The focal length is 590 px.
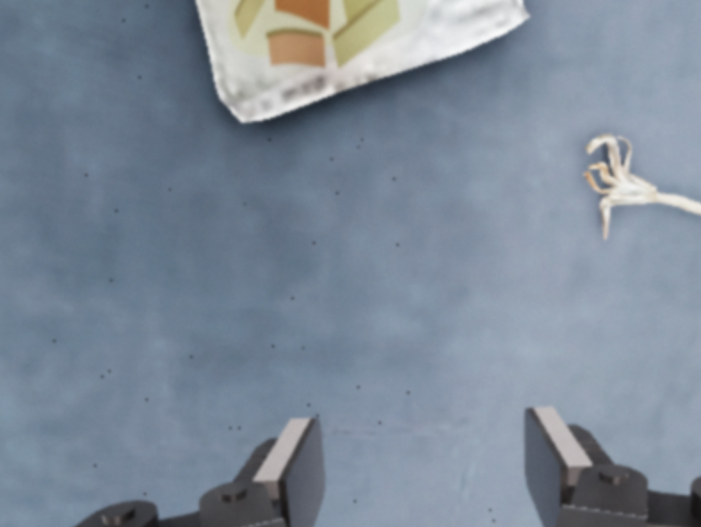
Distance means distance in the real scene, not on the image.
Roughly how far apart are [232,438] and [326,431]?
0.041 metres

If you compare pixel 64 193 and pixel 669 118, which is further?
pixel 64 193

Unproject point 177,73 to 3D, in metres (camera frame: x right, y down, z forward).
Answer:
(-0.063, -0.069, 0.235)

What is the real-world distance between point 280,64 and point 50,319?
0.140 meters

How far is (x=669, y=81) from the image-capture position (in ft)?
0.707

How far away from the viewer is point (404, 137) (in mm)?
229

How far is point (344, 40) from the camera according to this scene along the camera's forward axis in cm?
20.9

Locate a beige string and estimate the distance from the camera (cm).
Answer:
(627, 186), 21.9 cm

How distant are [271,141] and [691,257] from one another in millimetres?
172

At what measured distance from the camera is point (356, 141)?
0.231 metres

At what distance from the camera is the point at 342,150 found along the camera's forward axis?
9.15 inches

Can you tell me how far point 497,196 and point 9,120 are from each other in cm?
18.6

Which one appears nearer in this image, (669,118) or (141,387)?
(669,118)

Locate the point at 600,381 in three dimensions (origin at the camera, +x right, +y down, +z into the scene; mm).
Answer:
(106, 50, 235)

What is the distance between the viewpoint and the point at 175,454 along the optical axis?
0.259 metres

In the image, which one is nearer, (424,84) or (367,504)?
(424,84)

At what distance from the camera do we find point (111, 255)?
0.814 ft

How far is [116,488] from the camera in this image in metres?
0.264
